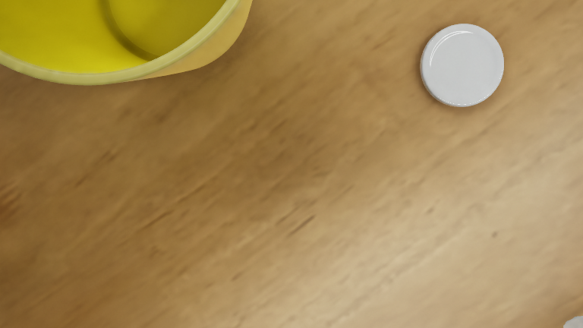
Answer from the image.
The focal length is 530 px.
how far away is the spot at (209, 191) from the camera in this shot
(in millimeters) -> 195
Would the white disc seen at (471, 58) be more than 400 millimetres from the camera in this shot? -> No.
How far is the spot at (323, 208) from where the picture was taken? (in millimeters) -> 195
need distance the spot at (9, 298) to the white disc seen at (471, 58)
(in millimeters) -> 192
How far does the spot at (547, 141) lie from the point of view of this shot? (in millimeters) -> 193
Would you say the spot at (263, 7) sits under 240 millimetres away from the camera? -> Yes.
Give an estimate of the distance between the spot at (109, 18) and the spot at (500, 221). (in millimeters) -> 160
